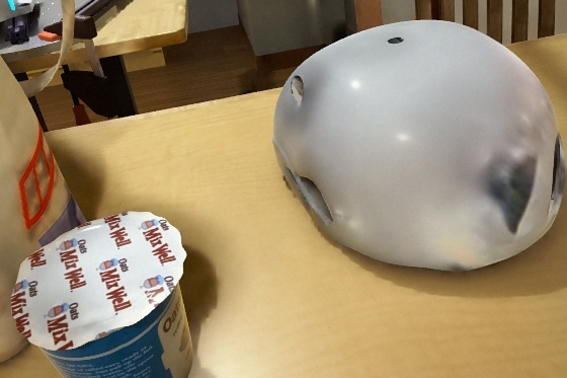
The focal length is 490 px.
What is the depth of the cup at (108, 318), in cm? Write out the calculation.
Physical size ≈ 9.0 cm
Opposite edges: (16, 325), (186, 313)
Size in pixels = √((186 − 16)² + (325 − 313)²) = 170 px
Distance = focal length × physical size ÷ size in pixels = 490 × 9.0 ÷ 170 = 25.9 cm
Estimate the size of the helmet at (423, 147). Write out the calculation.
Physical size ≈ 20.3 cm
Opposite edges: (287, 182), (555, 115)
Size in pixels = √((555 − 287)² + (182 − 115)²) = 276 px
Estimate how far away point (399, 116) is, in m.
0.326
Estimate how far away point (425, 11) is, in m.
0.829
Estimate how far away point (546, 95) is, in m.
0.345
